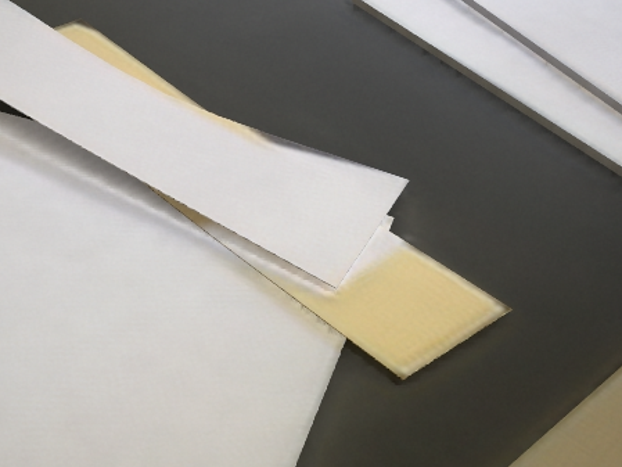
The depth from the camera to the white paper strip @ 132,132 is 0.283 meters.
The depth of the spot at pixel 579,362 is 0.239 meters.
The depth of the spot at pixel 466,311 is 0.247 meters.
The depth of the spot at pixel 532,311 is 0.251 meters.
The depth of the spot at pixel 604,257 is 0.266 meters.
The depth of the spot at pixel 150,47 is 0.331 meters.
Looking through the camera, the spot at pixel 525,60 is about 0.327 meters away.
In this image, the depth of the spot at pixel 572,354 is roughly 0.241 meters.
